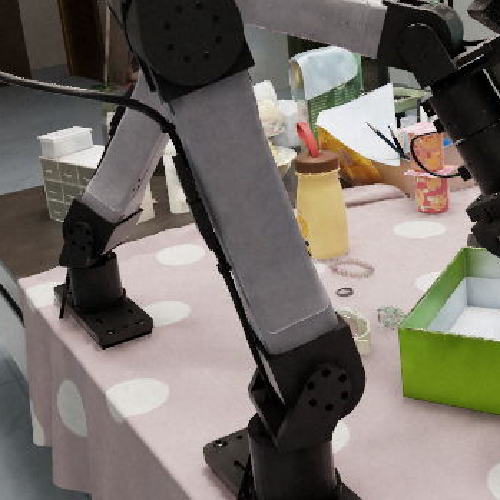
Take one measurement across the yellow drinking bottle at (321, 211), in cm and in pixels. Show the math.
True size: about 12.1 cm
Opposite edges: (317, 173), (326, 259)
Size in pixels = sqrt((326 - 317)^2 + (259 - 173)^2) = 86 px
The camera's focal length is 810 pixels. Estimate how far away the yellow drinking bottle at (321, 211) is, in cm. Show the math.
Depth = focal length * true size / size in pixels = 810 * 12.1 / 86 = 114.0 cm
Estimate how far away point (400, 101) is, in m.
1.457
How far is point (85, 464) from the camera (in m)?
0.999
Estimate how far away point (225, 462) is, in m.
0.673
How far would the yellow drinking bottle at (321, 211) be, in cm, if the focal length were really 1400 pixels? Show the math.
Depth = focal length * true size / size in pixels = 1400 * 12.1 / 86 = 197.0 cm
